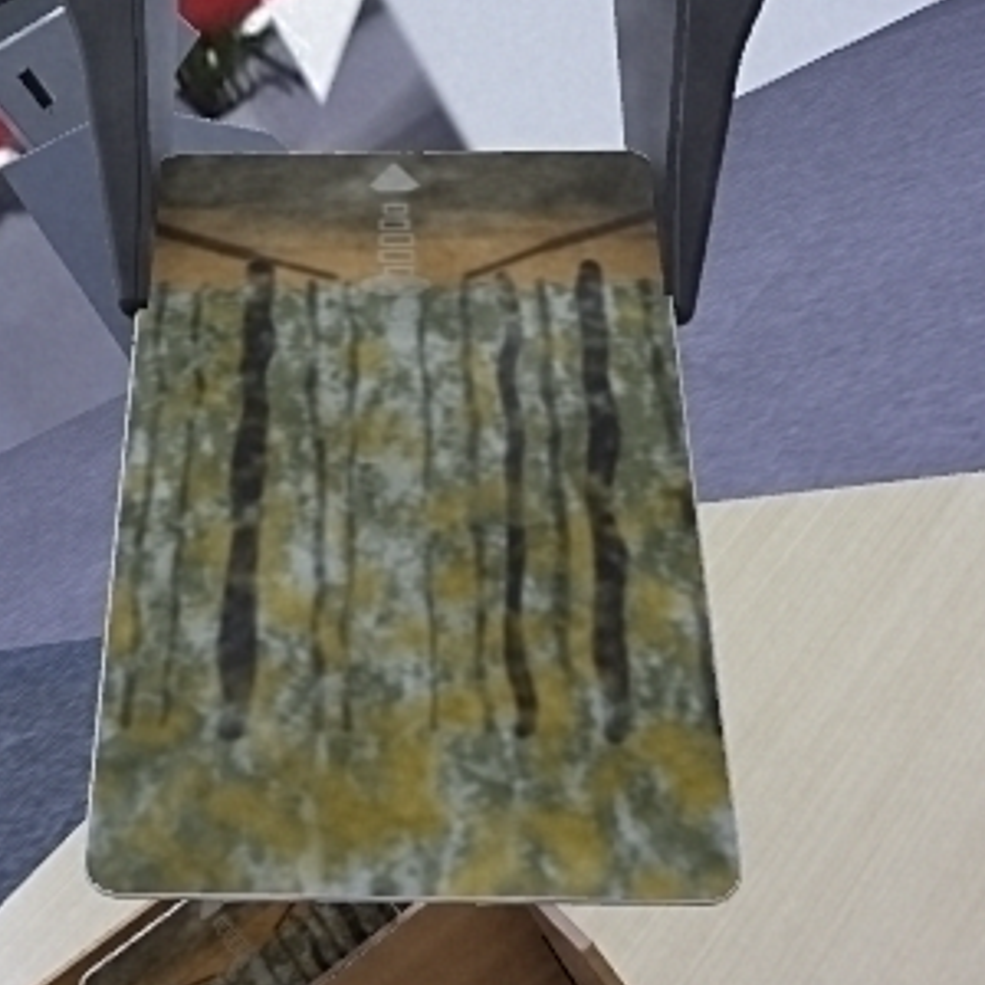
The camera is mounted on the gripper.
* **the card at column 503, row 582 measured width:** 54 mm.
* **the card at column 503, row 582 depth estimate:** 181 mm.
